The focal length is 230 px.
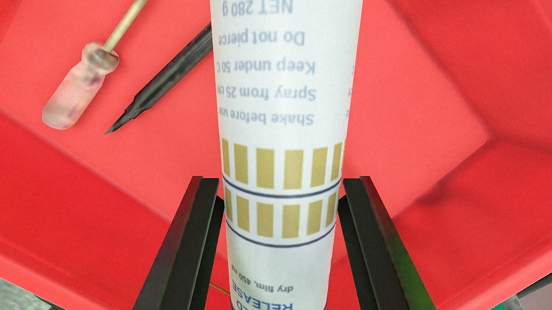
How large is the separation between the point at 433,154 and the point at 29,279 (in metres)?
0.27

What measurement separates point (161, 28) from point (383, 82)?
0.16 metres

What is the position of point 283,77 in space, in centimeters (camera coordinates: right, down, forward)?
(0.3, -2.5, 7.4)

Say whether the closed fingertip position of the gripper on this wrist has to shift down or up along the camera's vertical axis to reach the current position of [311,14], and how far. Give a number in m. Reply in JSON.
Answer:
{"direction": "up", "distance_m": 0.058}

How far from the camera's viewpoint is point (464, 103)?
0.560 ft

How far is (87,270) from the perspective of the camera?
13.0 cm

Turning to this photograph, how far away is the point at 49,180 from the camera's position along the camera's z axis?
0.15 metres

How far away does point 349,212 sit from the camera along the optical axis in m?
0.10

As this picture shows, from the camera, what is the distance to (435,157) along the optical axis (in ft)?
0.61

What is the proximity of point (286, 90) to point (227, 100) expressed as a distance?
0.079 feet

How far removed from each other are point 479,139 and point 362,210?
0.16m

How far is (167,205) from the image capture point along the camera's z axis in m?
0.19

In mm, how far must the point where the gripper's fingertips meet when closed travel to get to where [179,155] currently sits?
103

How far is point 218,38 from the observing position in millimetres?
82

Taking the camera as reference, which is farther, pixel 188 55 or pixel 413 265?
pixel 188 55

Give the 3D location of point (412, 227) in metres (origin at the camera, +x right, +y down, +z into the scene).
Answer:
(0.112, 0.060, 0.186)

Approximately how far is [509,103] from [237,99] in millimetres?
167

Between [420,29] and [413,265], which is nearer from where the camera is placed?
[413,265]

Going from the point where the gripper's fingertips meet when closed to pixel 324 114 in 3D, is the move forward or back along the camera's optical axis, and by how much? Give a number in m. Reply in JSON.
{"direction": "back", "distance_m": 0.032}

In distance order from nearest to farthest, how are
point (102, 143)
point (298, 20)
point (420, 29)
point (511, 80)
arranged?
1. point (298, 20)
2. point (511, 80)
3. point (420, 29)
4. point (102, 143)

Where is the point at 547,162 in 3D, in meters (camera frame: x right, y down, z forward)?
(0.173, 0.005, 0.144)

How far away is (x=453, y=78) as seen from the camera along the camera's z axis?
0.16m

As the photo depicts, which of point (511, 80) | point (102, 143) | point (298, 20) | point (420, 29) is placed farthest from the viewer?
point (102, 143)

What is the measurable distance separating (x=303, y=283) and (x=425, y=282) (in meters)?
0.10

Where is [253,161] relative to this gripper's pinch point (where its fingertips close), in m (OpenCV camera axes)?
(-0.011, -0.012, -0.027)

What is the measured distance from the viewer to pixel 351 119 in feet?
0.57
